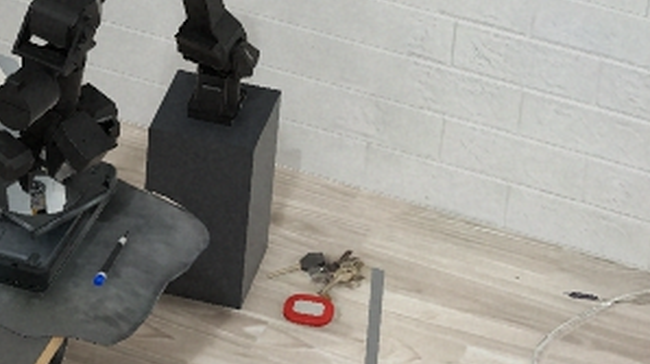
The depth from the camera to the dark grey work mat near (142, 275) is 4.44 meters.
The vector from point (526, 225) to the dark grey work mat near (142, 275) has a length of 0.72 meters.
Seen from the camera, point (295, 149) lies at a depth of 5.04 meters.
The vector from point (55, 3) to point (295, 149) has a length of 0.86 meters.
